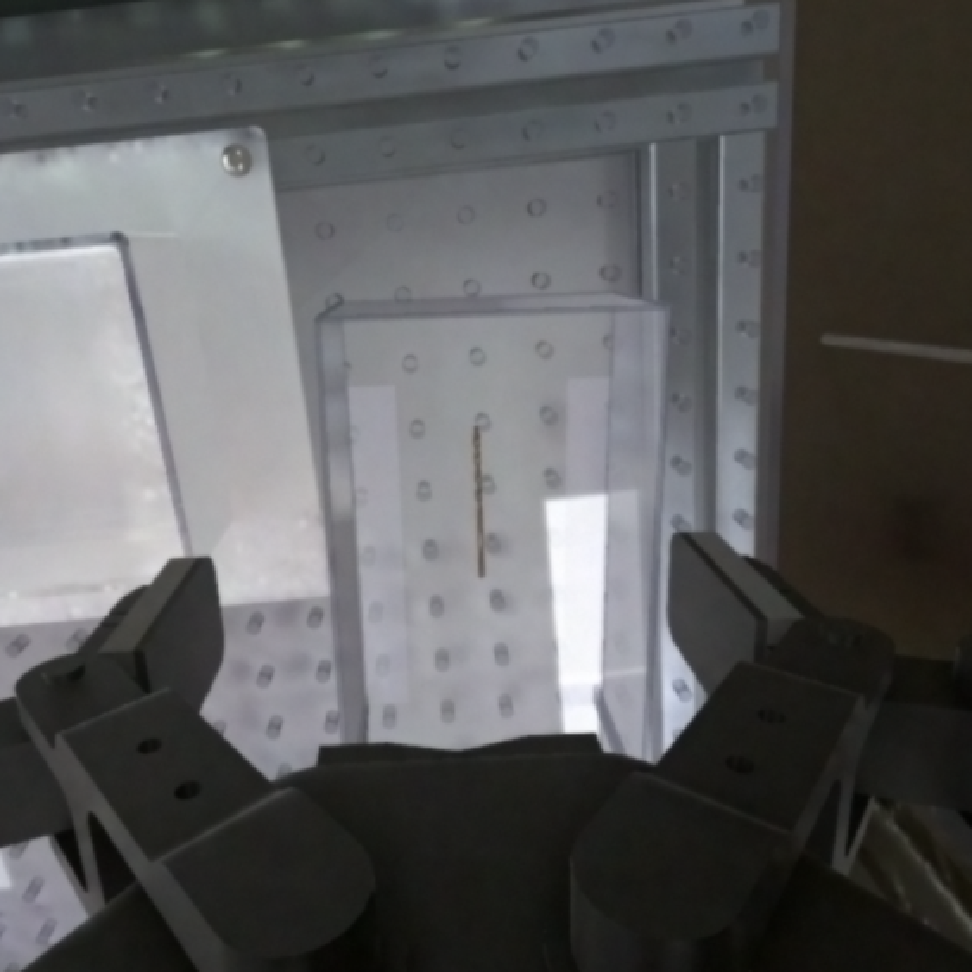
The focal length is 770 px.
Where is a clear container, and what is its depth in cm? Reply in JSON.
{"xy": [563, 487], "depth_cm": 29.1}
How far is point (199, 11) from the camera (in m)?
0.292
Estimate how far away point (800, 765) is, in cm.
6.8
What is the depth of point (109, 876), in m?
0.081
